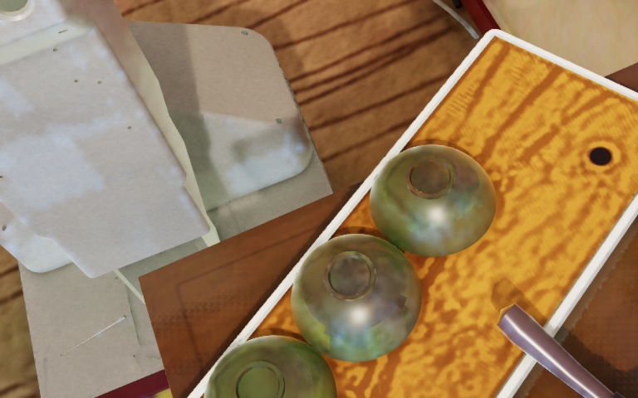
How far away does the green tea cup at (x=355, y=283) sit from the point where this was shot?
0.509 meters.
In this picture, how far from the camera is pixel (x=316, y=153)?
1.361 meters.
How far does the green tea cup at (x=355, y=283) sit from pixel (x=527, y=154)?
0.148 meters.
Give me the depth of pixel (x=310, y=128).
1.687 meters.
